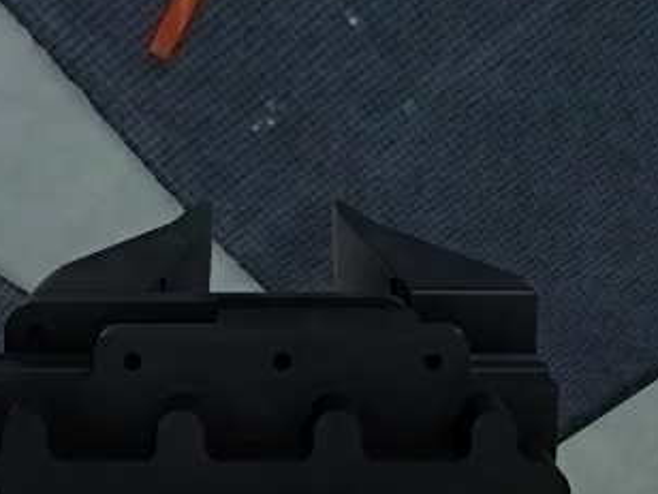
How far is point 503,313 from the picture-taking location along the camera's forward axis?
129mm

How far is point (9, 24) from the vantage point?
0.295 metres

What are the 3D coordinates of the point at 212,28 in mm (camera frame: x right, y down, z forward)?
(-47, -89, 311)

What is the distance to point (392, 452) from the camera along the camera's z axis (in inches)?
4.33

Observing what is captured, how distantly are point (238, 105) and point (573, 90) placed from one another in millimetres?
150

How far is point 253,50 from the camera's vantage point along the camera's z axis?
319mm

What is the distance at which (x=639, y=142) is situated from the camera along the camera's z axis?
0.381 m

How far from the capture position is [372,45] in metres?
0.330

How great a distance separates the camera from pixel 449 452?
111 mm

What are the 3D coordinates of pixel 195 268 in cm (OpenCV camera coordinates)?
(-2.8, 0.4, 16.7)

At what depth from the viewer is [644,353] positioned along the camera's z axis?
0.445 metres

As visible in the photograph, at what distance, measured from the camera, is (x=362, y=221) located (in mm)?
176

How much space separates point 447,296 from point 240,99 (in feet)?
0.720

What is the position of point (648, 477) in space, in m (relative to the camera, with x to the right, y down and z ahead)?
(0.179, 0.127, 0.494)
